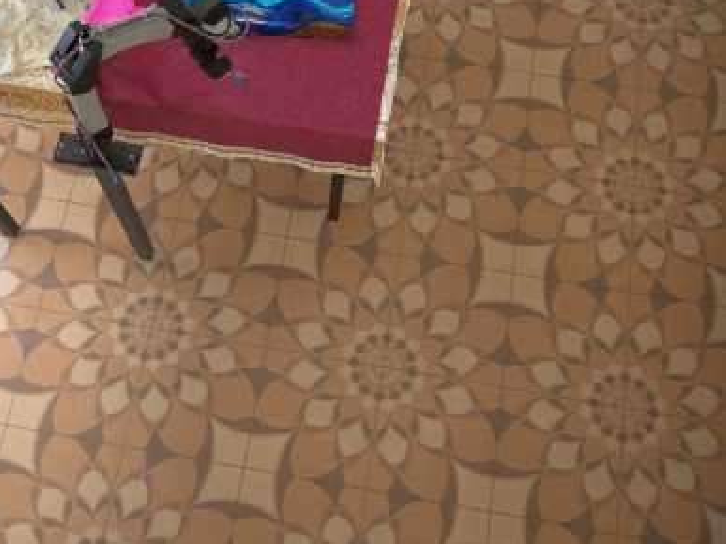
Which one's nearer, the surface at (137, 237) or the surface at (207, 131)? -> The surface at (207, 131) is in front.
Where along the depth axis is the surface at (34, 55), counting from the camera? -> The surface at (34, 55) sits about 2.21 m away.
Tell me how far it is between the surface at (34, 55) and the surface at (207, 131). -> The distance is about 0.48 m.
the depth at the surface at (178, 89)? -> Maybe 2.21 m.
Find the depth of the surface at (375, 135). -> Approximately 2.21 m.
